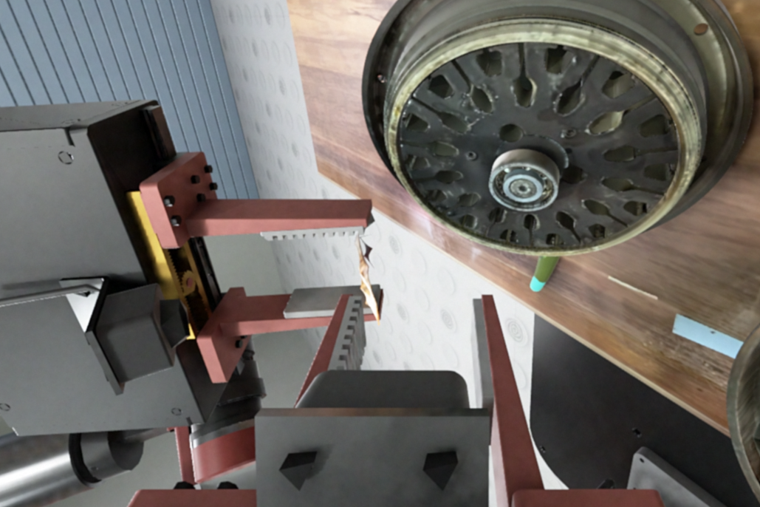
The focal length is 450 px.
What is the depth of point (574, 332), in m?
0.402
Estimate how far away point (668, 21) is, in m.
0.199
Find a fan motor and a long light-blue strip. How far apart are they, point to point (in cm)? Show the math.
Fan motor: pixel (515, 145), depth ~ 23.4 cm
Long light-blue strip: pixel (725, 341), depth ~ 28.9 cm
Gap across the image ~ 18.5 cm
Depth gap = 28.9 - 23.4 = 5.5 cm
Distance = sqrt(gap across the image**2 + depth gap**2) = sqrt(18.5**2 + 5.5**2) = 19.3 cm
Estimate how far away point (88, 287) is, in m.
0.163
